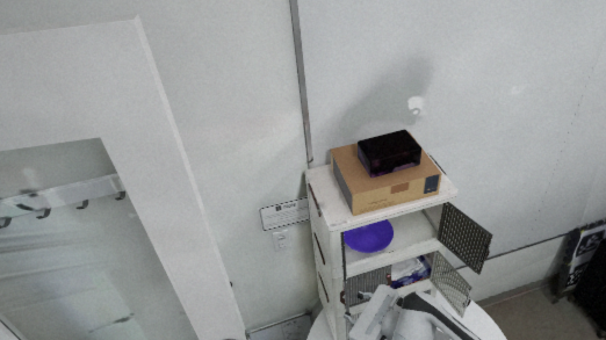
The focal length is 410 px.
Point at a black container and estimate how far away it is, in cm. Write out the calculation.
Position in the image: (382, 160)
Edge pixels: (359, 160), (419, 145)
Span in pixels = √((419 - 359)² + (160 - 145)²) = 62 px
Real span ≈ 19.9 cm
Depth = focal length × real span / span in pixels = 410 × 19.9 / 62 = 131.6 cm
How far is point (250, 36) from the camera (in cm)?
119.3
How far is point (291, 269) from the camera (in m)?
1.888
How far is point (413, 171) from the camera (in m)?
1.335
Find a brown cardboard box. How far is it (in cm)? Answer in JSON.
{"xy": [366, 188], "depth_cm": 128.6}
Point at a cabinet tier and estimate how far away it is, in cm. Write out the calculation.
Position in the image: (449, 225)
Edge pixels: (320, 246), (457, 207)
Span in pixels = √((457 - 320)² + (246 - 207)²) = 142 px
Real span ≈ 50.1 cm
Depth = focal length × real span / span in pixels = 410 × 50.1 / 142 = 144.7 cm
